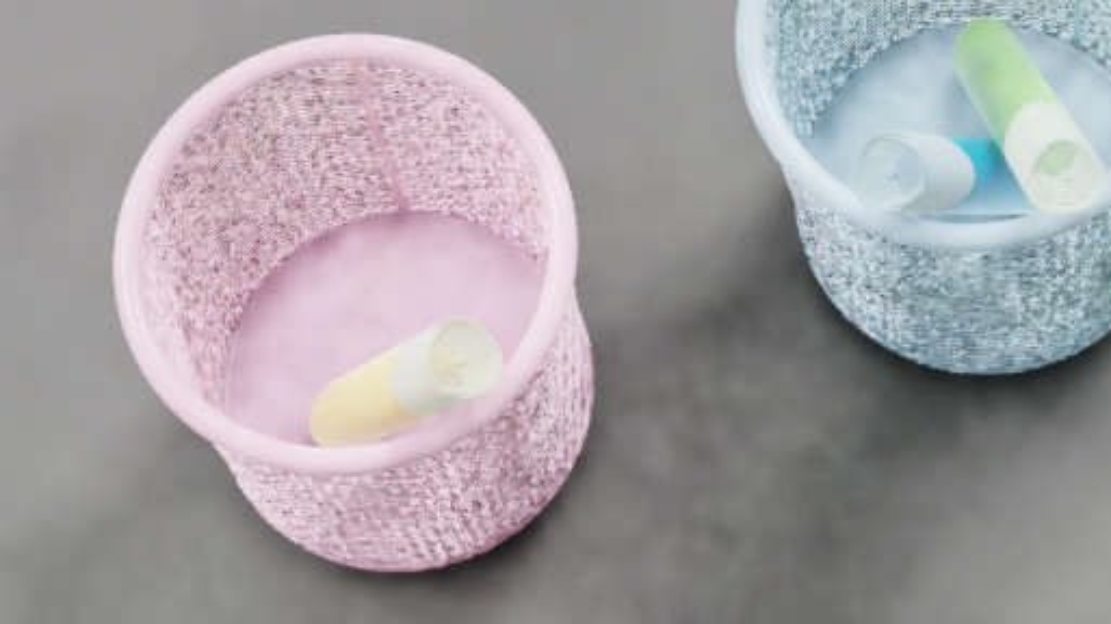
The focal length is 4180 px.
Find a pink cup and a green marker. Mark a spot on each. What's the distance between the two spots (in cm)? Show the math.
Pink cup: at (295, 326), depth ≈ 90.6 cm
Green marker: at (1001, 70), depth ≈ 85.4 cm
Gap across the image ≈ 15.9 cm
Depth gap = 90.6 − 85.4 = 5.2 cm
Total distance = √(gap across the image² + depth gap²) = √(15.9² + 5.2²) = 16.7 cm
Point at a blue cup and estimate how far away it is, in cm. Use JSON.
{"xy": [925, 315], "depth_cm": 87.4}
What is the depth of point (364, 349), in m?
0.904
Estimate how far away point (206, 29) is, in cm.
93.6
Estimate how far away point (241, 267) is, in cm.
91.6
